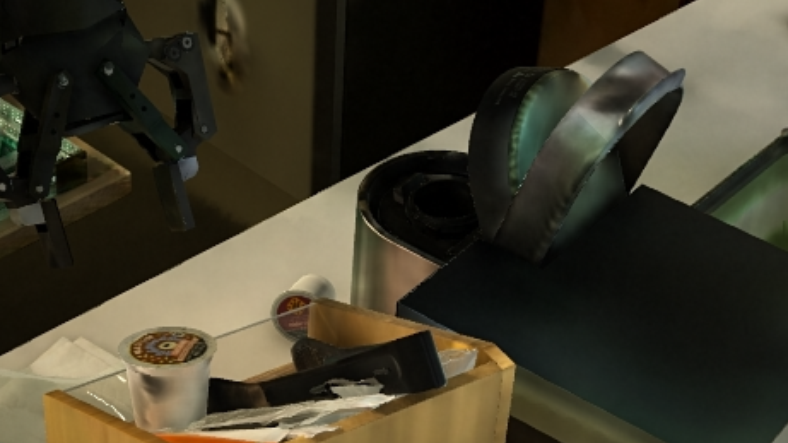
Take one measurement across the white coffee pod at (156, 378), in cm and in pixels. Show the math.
Actual span ≈ 4.0 cm
Edge pixels: (128, 378), (208, 378)
Span in the image = 208 - 128 = 80 px
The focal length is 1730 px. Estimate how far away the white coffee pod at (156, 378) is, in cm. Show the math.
Depth = focal length * actual span / span in the image = 1730 * 4.0 / 80 = 86.5 cm
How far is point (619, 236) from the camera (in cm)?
106.7
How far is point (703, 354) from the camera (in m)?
0.989
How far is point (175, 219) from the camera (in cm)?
95.3
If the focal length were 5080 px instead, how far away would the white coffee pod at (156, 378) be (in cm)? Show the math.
Depth = focal length * actual span / span in the image = 5080 * 4.0 / 80 = 254.0 cm
